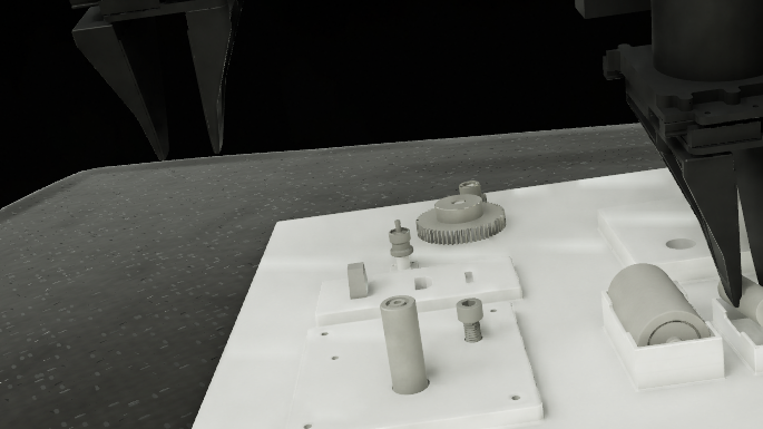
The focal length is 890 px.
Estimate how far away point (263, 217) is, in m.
0.735
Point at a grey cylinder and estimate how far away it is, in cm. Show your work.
Location: (409, 340)
Opposite edges: (396, 295), (411, 394)
Size in pixels = √((411 − 396)² + (394 − 295)²) = 100 px
Physical size ≈ 4.4 cm
Depth = focal length × physical size / size in pixels = 890 × 4.4 / 100 = 39.2 cm
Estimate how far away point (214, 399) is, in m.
0.434
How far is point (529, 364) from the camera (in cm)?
40.9
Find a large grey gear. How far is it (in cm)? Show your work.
Location: (432, 222)
Opposite edges: (416, 224), (504, 214)
Size in pixels = √((504 − 416)² + (224 − 214)²) = 89 px
Physical size ≈ 6.1 cm
Depth = focal length × physical size / size in pixels = 890 × 6.1 / 89 = 61.0 cm
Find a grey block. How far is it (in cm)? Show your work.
Location: (356, 283)
Opposite edges: (355, 262), (360, 298)
Size in pixels = √((360 − 355)² + (298 − 262)²) = 36 px
Physical size ≈ 2.1 cm
Depth = focal length × physical size / size in pixels = 890 × 2.1 / 36 = 51.9 cm
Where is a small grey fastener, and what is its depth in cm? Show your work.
Location: (471, 312)
Opposite edges: (468, 298), (473, 343)
Size in pixels = √((473 − 468)² + (343 − 298)²) = 45 px
Physical size ≈ 2.2 cm
Depth = focal length × physical size / size in pixels = 890 × 2.2 / 45 = 43.5 cm
